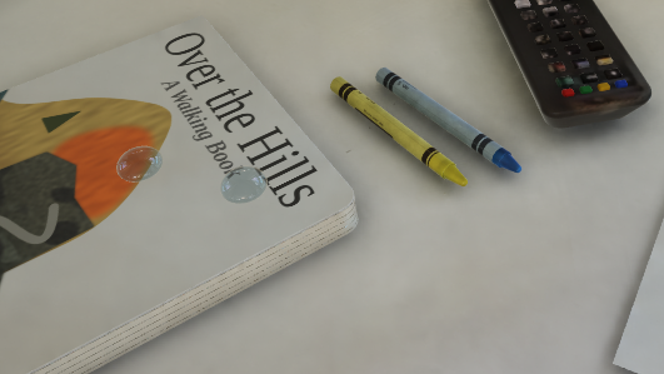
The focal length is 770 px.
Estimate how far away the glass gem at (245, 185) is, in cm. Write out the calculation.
Real size ~ 1.8 cm
Opposite edges: (220, 185), (266, 185)
Apparent size = 266 - 220 = 46 px
Depth = focal length * real size / apparent size = 770 * 1.8 / 46 = 30.1 cm
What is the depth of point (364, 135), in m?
0.349
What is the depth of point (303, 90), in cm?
37.5
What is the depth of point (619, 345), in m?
0.261
